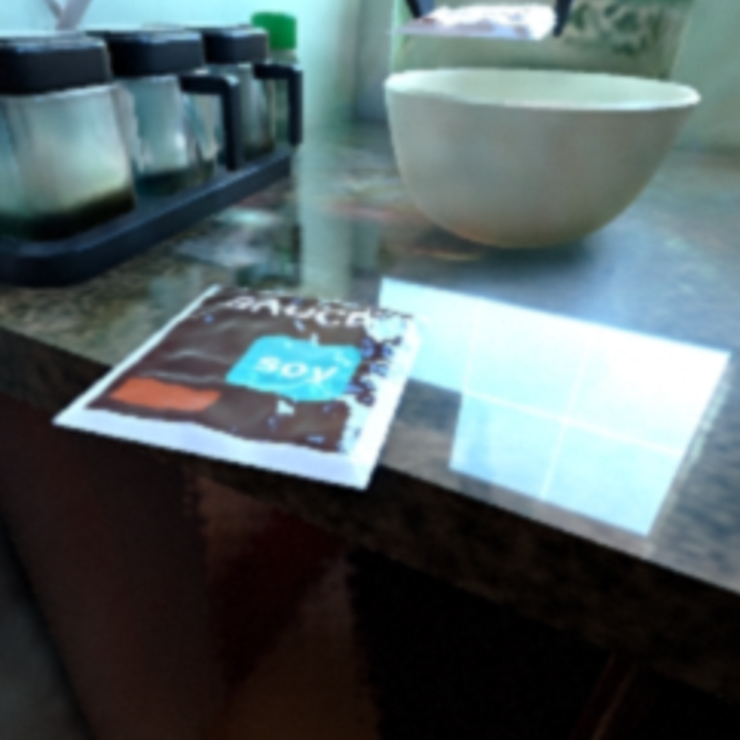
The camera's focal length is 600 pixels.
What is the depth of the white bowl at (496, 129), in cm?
29.5
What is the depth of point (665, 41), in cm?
40.6
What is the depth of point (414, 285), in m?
0.292
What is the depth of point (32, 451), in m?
0.358
